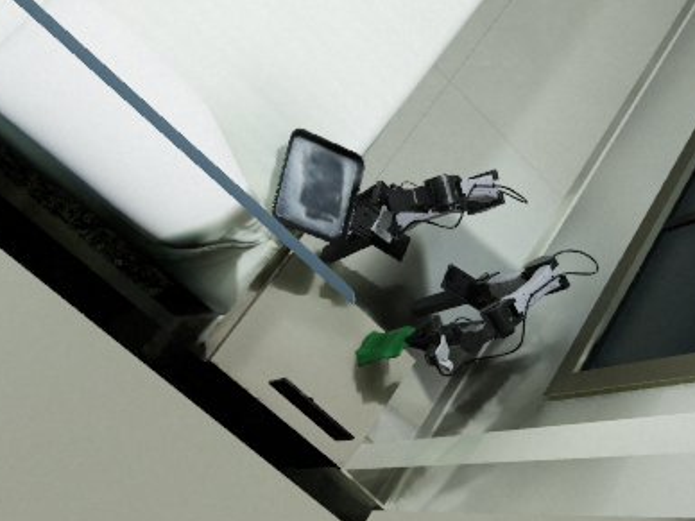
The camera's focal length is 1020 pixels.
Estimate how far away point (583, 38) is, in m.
3.924
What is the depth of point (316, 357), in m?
2.714
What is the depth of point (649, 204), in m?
3.189
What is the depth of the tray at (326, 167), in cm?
267.6
